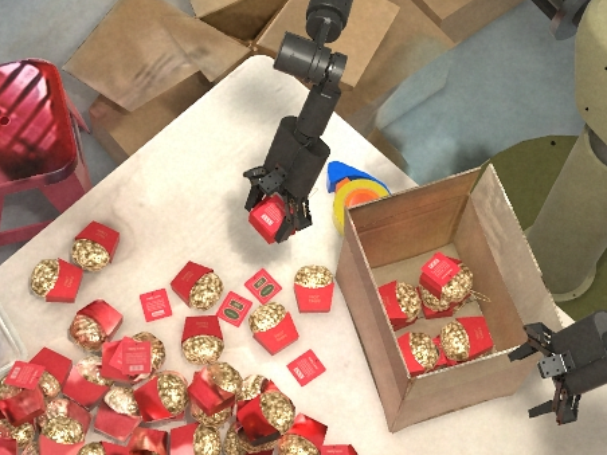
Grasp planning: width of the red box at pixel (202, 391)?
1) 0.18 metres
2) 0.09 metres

2) 0.09 metres

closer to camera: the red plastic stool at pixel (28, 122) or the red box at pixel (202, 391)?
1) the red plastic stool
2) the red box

2) the red box

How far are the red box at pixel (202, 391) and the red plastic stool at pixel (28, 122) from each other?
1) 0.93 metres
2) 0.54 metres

1) 0.93 metres

